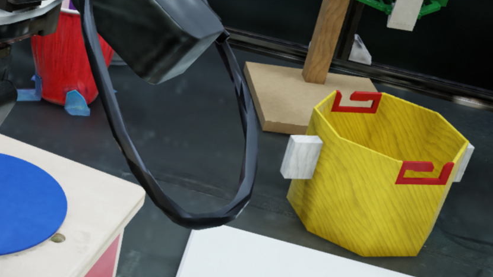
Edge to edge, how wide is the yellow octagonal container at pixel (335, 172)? 12.9 cm
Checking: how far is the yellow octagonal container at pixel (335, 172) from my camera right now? 64.0 cm
